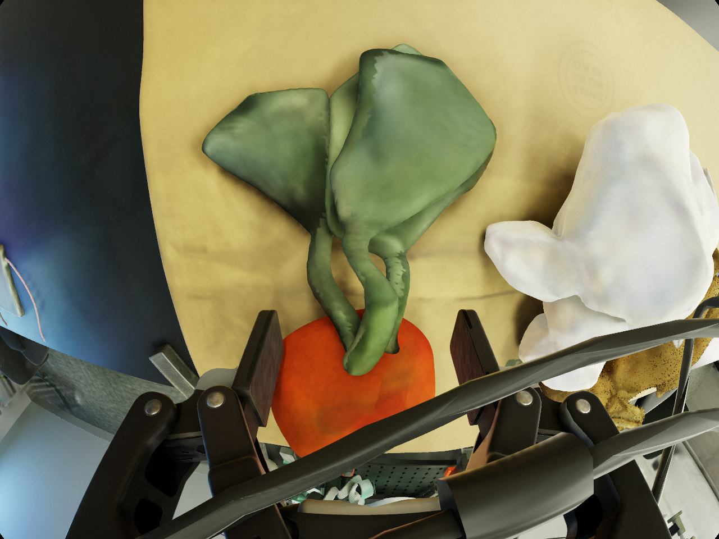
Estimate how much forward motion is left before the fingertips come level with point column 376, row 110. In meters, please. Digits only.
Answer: 0.018
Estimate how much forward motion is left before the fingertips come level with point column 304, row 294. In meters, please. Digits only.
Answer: 0.042
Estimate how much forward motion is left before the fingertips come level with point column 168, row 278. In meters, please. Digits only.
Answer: 0.041
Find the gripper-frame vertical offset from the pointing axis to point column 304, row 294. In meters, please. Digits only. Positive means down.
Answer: +0.019
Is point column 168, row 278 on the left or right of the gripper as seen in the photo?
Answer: left
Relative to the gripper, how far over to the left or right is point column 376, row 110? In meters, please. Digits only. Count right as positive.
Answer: +0.003
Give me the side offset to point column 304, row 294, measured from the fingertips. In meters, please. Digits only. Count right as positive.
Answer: -0.033
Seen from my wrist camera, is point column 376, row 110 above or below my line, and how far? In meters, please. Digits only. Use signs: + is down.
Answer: -0.075
